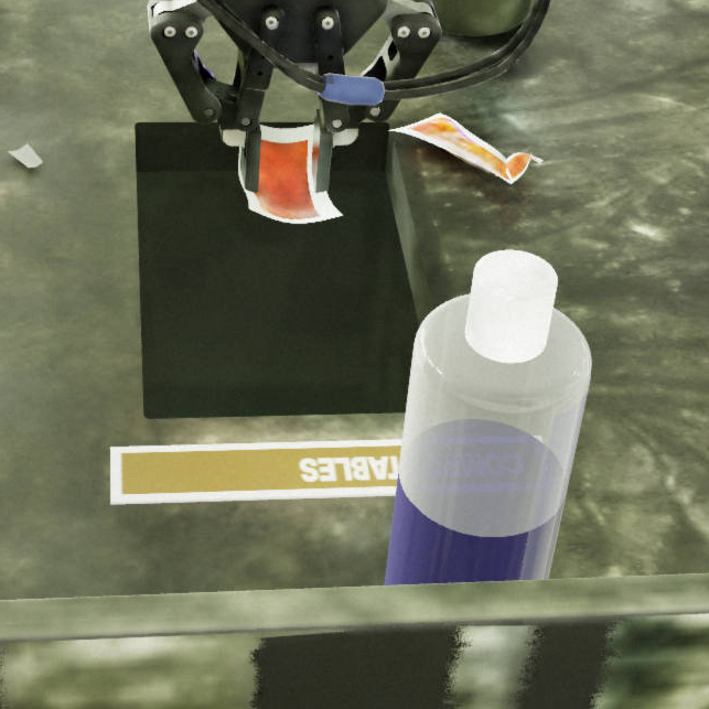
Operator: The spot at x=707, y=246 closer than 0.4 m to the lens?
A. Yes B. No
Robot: B.
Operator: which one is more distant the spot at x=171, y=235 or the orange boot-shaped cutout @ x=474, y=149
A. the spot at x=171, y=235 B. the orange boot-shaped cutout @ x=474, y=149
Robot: A.
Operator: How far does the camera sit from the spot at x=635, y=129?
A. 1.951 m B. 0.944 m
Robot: B.
